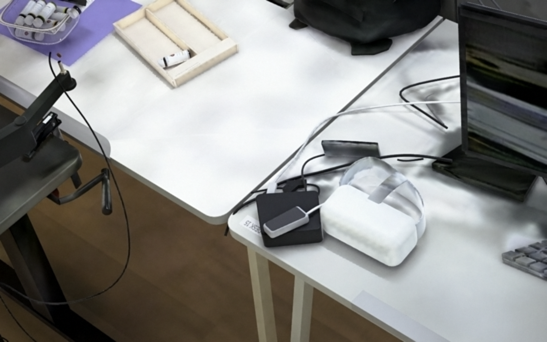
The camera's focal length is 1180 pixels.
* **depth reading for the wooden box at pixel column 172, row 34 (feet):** 9
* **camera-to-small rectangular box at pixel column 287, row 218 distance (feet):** 7
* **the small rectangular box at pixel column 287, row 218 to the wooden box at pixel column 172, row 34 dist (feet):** 2
